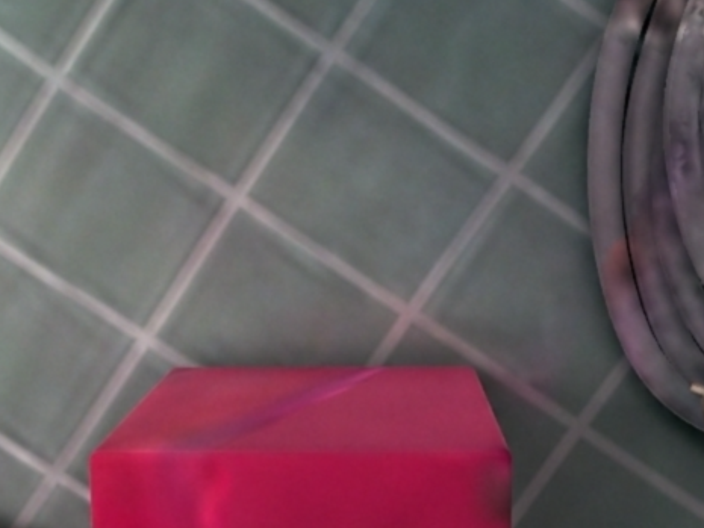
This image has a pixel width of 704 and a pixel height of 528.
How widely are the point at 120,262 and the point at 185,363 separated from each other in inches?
1.09

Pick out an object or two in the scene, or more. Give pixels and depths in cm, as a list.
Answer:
- gray coiled power cord (668, 171): 22.7 cm

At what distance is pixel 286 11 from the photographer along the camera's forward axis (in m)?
0.237

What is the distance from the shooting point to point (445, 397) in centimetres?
21.3

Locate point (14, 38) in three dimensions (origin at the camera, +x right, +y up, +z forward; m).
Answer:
(-0.075, 0.050, 0.239)

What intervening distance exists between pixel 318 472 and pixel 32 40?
125 millimetres

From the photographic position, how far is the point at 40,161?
24.2 cm

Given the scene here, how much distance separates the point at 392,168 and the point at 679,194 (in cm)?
6.3

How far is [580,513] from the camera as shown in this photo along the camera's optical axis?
0.249 meters

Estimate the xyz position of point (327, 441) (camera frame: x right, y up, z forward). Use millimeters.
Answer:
(-4, -31, 182)

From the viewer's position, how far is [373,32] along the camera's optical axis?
238 millimetres

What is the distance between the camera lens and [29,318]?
245 mm

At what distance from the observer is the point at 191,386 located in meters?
0.225

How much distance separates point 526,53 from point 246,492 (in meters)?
0.119

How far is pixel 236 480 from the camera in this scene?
0.579ft
